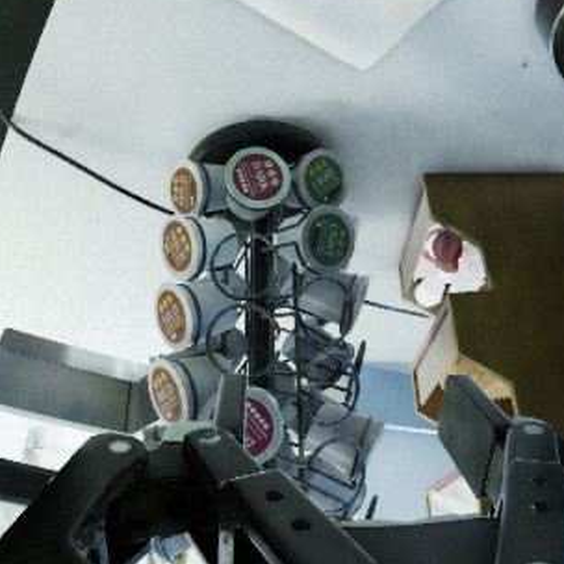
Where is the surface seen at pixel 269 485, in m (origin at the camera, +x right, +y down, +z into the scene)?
(-0.002, 0.036, 0.095)

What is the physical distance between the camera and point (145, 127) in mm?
469

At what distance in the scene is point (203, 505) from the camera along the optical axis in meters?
0.12

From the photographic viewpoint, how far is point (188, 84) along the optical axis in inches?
16.89

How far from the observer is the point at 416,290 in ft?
2.11

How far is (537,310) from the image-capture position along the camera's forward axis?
45.2cm

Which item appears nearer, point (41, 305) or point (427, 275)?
point (427, 275)

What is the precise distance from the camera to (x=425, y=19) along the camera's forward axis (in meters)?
0.38

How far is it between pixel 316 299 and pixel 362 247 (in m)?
0.22

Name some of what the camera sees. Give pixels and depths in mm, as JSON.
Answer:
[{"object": "black pod rack", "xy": [262, 268], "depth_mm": 466}, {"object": "coffee pod", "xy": [314, 179], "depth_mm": 439}]

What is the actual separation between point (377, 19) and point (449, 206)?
0.20m

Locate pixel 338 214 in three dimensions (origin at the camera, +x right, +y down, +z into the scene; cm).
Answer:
(4.2, -5.0, 42.0)

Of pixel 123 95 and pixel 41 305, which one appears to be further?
pixel 41 305

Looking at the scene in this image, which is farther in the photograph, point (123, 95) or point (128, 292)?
point (128, 292)

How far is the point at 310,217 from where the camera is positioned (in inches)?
15.98

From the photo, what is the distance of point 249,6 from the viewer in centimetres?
36.7

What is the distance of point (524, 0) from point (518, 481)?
0.38m

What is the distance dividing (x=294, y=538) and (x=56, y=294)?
0.72 meters
